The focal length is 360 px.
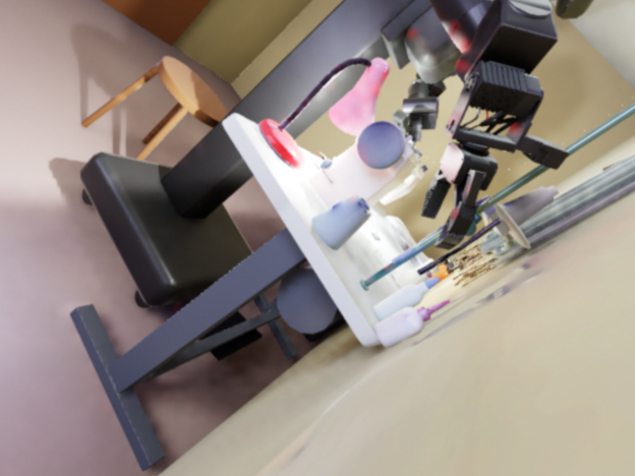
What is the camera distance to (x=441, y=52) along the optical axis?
0.977 meters

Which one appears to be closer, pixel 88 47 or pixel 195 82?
pixel 195 82

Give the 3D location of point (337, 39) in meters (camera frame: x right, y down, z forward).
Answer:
(0.060, -0.607, 1.089)

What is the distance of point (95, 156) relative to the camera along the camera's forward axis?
3.887ft

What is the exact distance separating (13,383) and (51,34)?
174.1cm

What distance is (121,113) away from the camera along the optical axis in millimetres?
1822

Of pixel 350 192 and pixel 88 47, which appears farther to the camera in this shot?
pixel 88 47

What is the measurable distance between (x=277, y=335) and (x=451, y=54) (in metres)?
1.349

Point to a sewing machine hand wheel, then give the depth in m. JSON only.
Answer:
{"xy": [378, 153], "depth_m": 0.751}

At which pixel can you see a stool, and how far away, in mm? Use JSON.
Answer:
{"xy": [205, 99], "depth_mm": 1503}

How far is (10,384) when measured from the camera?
79.9 centimetres

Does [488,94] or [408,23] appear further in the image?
[408,23]

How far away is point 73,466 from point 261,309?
1.004 m

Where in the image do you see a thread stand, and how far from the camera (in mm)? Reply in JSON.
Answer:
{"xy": [502, 226], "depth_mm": 654}

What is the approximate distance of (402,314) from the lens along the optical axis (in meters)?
0.590

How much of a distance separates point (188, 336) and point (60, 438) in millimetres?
364

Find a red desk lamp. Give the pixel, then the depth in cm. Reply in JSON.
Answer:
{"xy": [350, 113], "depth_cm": 82.4}

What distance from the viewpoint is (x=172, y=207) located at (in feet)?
4.321

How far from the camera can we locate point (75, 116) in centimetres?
152.3

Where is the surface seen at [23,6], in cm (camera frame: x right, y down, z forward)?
(-140.2, -110.5, 169.5)

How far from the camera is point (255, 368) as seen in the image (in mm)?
1487
